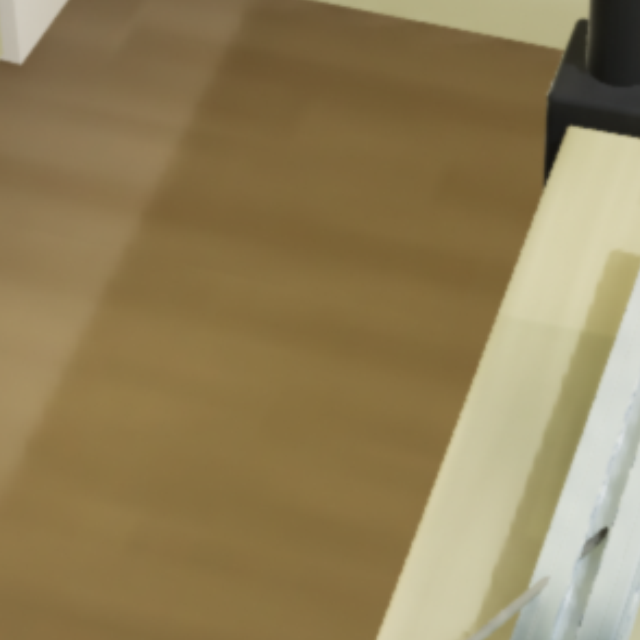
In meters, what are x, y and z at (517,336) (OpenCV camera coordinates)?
(0.082, 0.007, 1.197)

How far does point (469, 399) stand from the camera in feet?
3.845

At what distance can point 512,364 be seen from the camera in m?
1.186

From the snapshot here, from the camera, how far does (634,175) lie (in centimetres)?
126.8

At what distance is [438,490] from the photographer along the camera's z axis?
3.728ft

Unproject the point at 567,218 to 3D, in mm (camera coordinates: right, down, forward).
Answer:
(108, -44, 1248)

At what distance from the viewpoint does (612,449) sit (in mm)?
1100

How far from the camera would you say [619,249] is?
1234 mm

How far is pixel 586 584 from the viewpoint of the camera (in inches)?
41.99

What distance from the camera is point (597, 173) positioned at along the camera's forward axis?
4.164 ft

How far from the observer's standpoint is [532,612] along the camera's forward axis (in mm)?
1043

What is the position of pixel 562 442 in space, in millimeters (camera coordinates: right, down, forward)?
(98, 50, 1153)
